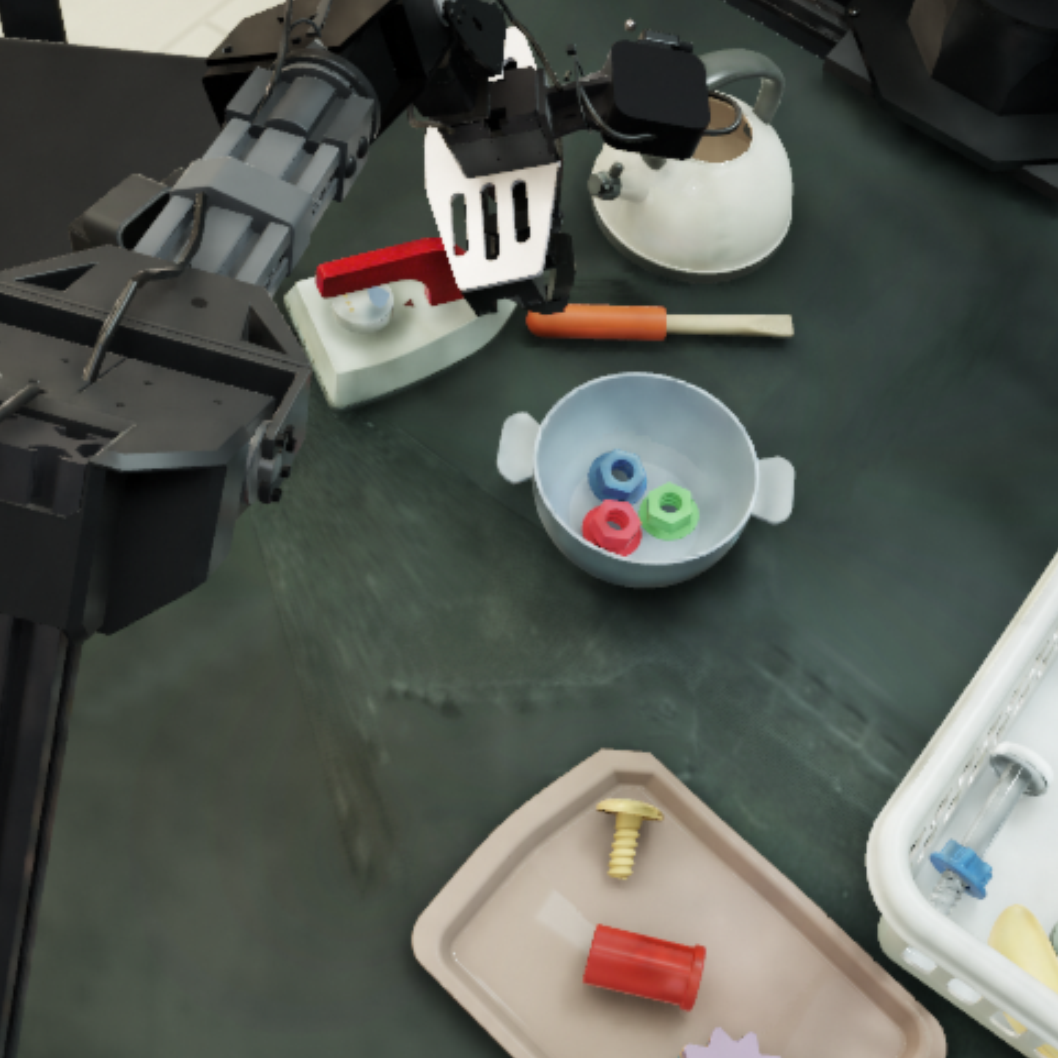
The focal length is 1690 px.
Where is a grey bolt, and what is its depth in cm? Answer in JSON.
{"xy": [1017, 773], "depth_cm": 86.4}
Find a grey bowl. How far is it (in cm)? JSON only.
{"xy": [608, 419], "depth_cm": 93.4}
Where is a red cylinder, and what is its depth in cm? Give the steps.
Position in the image: (605, 968)
Edges: (589, 951), (701, 979)
Apparent span = √((701 − 589)² + (979 − 951)²) = 115 px
Actual span ≈ 5.2 cm
Depth = focal length × actual span / apparent span = 1690 × 5.2 / 115 = 76.4 cm
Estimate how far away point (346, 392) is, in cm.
91.8
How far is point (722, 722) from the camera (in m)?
0.877
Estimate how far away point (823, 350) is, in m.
1.019
